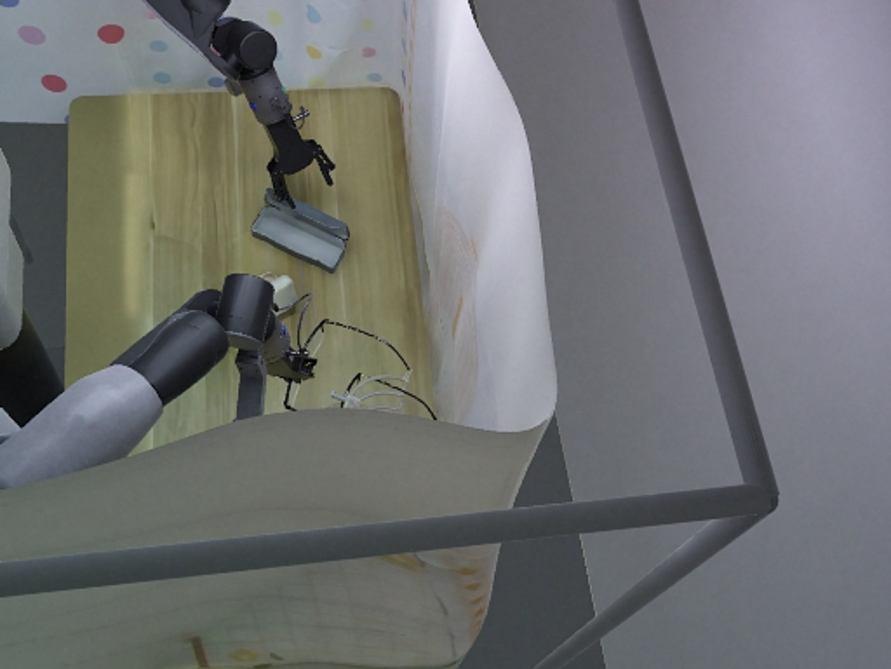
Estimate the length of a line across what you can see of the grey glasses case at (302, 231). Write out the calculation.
Actual size ≈ 16.0 cm
Edges: (259, 210), (344, 251)
Size in the image = √((344 − 259)² + (251 − 210)²) = 94 px
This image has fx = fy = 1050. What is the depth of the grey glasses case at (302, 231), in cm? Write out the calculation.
Distance from the camera = focal length × actual size / size in the image = 1050 × 16.0 / 94 = 178.7 cm
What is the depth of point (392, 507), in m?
1.096
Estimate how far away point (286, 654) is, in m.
1.489
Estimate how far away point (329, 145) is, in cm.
192.5
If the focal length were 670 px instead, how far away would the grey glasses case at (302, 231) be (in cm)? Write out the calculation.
Distance from the camera = focal length × actual size / size in the image = 670 × 16.0 / 94 = 114.0 cm
